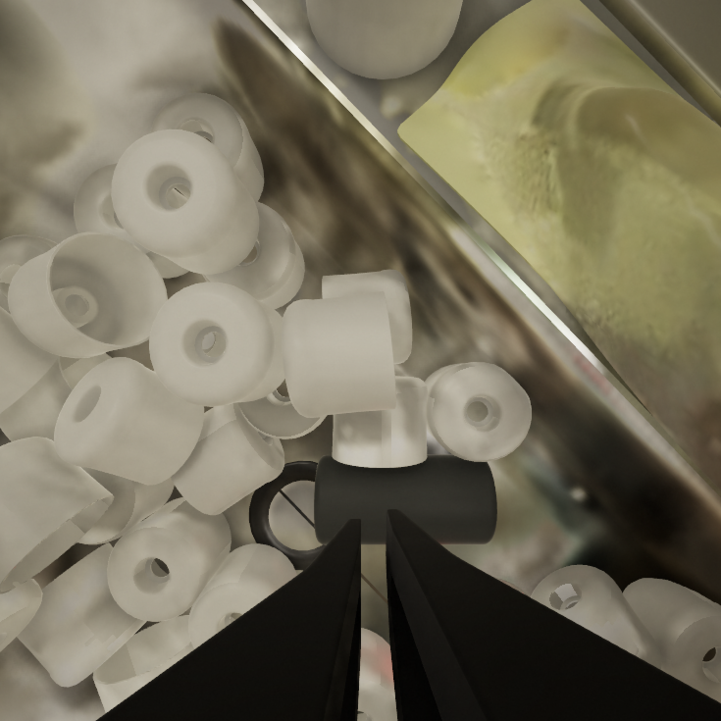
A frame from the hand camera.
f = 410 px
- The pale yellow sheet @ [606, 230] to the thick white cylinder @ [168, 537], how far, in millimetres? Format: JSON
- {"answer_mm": 253}
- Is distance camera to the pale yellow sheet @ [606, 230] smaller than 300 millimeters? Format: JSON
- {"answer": true}
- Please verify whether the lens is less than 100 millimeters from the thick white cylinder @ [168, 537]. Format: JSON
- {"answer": false}
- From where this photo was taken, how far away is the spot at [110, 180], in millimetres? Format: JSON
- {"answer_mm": 232}
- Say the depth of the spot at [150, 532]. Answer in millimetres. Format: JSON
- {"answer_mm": 232}
